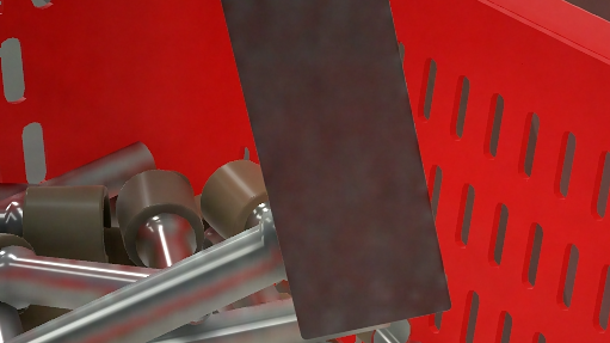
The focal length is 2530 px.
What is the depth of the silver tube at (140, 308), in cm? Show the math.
Actual size ≈ 1.2 cm
Endpoints: (128, 284), (155, 338)
Size in the image = sqrt((155 - 128)^2 + (338 - 284)^2) = 60 px
Depth = focal length * actual size / size in the image = 2530 * 1.2 / 60 = 50.6 cm
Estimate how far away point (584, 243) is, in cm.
60.3
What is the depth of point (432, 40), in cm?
64.4
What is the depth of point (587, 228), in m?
0.602
